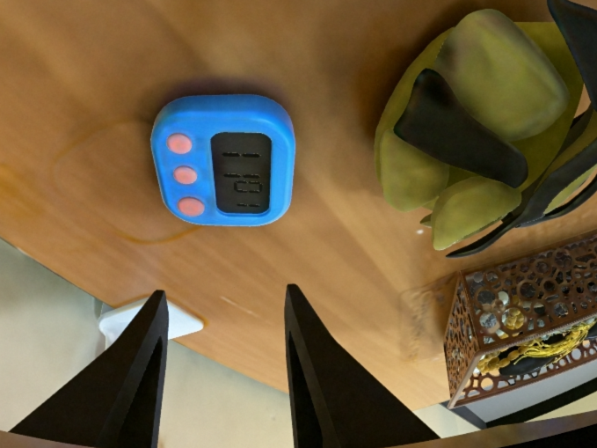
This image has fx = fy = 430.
### Determine whether the brown plastic basket at (467, 278) is located at a distance greater than 20 inches from the camera. True or false?
False

### distance camera the blue digital timer at (238, 143)
6.7 inches

### Distance from the yellow tassel strings at (564, 341) to the brown plastic basket at (467, 278)?
6.2 inches

